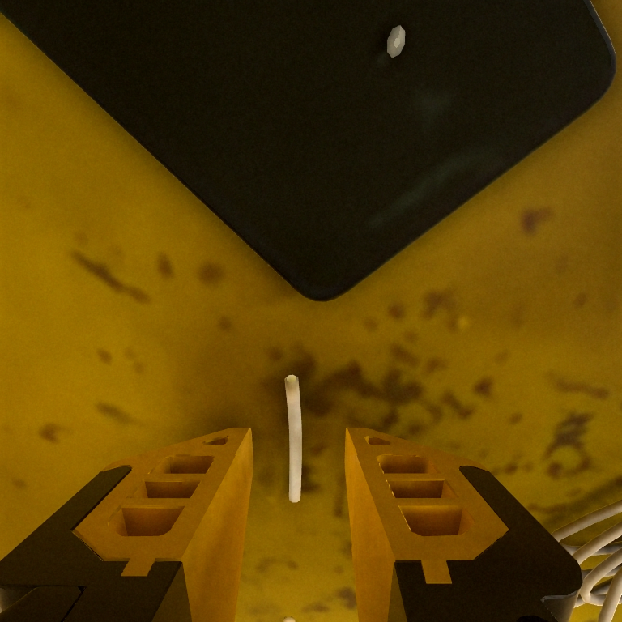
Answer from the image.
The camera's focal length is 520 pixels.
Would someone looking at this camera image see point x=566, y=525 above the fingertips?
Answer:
No.
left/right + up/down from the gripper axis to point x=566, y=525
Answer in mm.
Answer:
The gripper should go 81 millimetres right and 36 millimetres down.
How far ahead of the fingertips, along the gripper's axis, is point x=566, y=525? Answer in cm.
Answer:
Estimated 0.6 centimetres.
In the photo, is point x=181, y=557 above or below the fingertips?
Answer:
Point x=181, y=557 appears below the fingertips in the photo.
